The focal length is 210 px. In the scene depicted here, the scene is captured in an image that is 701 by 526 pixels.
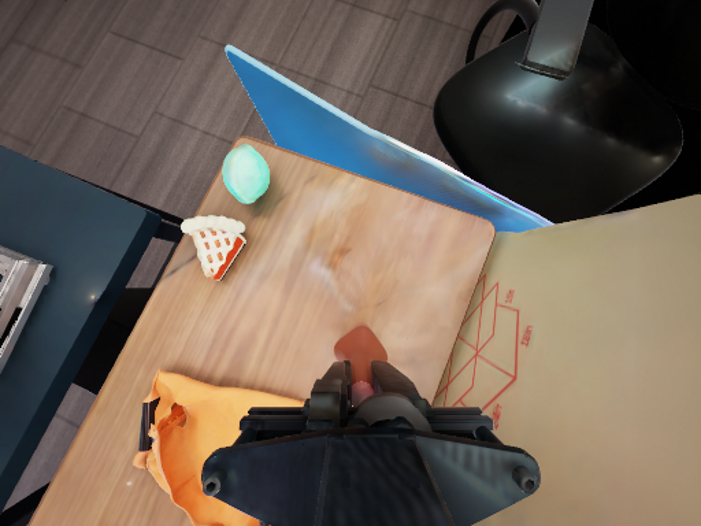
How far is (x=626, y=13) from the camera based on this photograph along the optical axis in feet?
1.542

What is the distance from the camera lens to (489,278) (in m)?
0.227

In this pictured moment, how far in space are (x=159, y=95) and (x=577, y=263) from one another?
5.873ft

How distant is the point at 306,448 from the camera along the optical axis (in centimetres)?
6.4

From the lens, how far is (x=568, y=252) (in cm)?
15.8

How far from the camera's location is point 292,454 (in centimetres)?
6.4

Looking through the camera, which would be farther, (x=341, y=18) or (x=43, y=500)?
(x=341, y=18)

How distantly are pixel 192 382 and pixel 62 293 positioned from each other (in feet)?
0.648

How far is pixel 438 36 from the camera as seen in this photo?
3.723 ft

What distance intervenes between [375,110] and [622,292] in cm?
126.8

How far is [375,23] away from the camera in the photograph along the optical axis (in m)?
1.153

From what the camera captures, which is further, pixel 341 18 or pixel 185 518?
pixel 341 18

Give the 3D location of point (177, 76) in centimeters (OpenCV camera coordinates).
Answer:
(-94.2, -101.7, 114.5)

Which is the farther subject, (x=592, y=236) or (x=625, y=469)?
(x=592, y=236)

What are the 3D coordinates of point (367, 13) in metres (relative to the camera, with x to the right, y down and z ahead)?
(0.095, -1.380, 1.162)

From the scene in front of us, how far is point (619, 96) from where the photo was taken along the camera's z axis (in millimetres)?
507

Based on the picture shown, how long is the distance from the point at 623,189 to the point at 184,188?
1598 millimetres
